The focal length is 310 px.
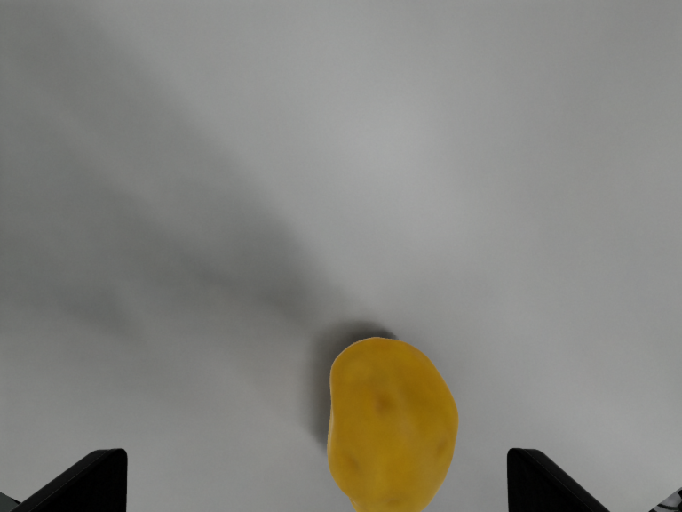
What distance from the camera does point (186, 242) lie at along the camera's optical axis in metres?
0.148

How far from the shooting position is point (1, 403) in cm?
15.5

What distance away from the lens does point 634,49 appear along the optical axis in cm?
15.6

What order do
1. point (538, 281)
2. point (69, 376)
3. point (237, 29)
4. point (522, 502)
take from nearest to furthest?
point (522, 502) → point (237, 29) → point (69, 376) → point (538, 281)

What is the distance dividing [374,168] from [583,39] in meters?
0.120

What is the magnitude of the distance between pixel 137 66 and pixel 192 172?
0.045m

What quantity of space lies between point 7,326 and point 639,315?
357 millimetres

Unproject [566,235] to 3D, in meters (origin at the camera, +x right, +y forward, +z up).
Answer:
(0.130, 0.177, 0.012)

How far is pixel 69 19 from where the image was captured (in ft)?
0.394

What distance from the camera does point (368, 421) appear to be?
0.428ft

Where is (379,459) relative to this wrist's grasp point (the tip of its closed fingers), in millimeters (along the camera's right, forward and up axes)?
(21, 44, -30)

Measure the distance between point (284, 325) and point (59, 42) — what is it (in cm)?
15.3

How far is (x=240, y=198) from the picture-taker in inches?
5.76

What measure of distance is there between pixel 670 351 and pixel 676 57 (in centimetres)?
18.5

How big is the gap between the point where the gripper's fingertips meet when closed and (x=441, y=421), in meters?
0.074

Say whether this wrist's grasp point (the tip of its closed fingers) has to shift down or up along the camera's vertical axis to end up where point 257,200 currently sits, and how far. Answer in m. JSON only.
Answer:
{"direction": "up", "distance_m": 0.081}

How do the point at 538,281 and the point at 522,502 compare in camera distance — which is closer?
the point at 522,502

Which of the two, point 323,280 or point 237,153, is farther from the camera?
point 323,280

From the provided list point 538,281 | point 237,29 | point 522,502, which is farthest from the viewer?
point 538,281

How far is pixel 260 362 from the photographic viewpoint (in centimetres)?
17.0

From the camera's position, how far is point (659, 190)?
0.179 metres

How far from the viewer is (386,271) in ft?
0.547

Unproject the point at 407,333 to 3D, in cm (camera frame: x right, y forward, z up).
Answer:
(3.8, 17.9, -4.5)

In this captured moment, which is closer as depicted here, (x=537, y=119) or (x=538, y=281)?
(x=537, y=119)

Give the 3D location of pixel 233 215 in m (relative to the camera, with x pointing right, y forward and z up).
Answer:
(-0.052, 0.148, 0.019)

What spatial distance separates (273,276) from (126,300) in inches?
2.81

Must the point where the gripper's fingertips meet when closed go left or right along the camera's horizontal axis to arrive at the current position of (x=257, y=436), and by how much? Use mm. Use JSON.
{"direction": "left", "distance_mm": 44}
